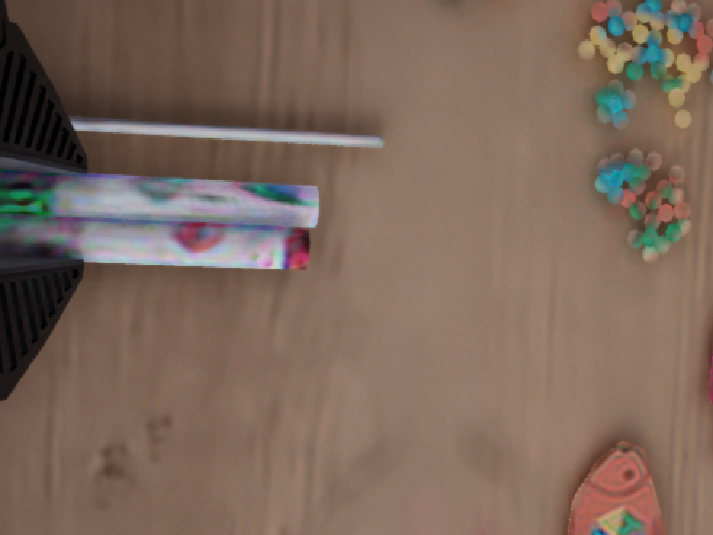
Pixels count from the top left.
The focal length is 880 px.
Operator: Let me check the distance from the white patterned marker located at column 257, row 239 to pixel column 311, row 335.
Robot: around 5.0 cm
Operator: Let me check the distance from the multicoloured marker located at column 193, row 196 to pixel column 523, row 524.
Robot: around 14.8 cm
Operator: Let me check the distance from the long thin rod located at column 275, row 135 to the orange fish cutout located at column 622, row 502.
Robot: around 15.8 cm
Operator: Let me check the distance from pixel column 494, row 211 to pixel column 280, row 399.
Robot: around 8.5 cm
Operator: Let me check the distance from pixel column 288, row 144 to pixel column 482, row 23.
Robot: around 7.0 cm
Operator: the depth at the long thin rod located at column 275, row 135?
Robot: around 24.3 cm
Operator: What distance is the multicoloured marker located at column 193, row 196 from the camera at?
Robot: around 20.9 cm
